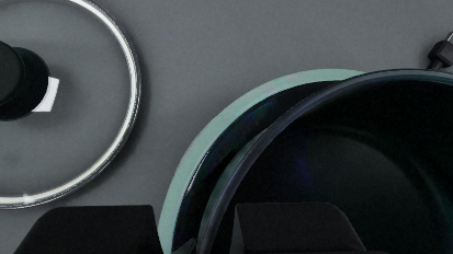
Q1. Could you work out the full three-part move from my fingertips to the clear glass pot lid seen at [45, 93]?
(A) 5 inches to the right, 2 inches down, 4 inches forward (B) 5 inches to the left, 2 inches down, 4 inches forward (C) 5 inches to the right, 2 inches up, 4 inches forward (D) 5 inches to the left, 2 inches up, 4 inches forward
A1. (D) 5 inches to the left, 2 inches up, 4 inches forward

